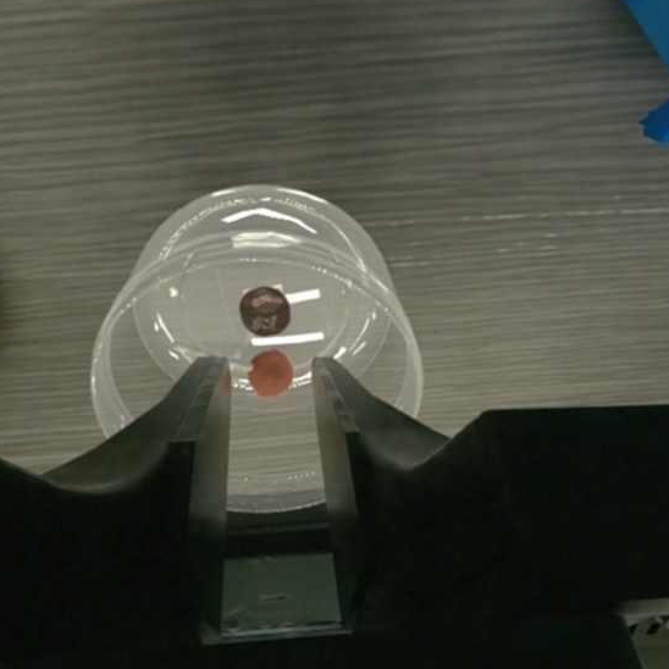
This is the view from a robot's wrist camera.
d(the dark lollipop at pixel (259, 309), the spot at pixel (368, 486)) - 9cm
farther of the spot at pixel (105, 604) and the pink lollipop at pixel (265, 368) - The pink lollipop at pixel (265, 368)
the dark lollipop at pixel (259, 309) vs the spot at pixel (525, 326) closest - The dark lollipop at pixel (259, 309)
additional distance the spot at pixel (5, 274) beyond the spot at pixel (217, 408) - 5cm
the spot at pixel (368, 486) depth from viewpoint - 8cm
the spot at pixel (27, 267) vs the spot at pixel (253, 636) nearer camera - The spot at pixel (27, 267)
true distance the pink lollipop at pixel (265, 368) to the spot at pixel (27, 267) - 8cm
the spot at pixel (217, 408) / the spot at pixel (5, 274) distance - 10cm
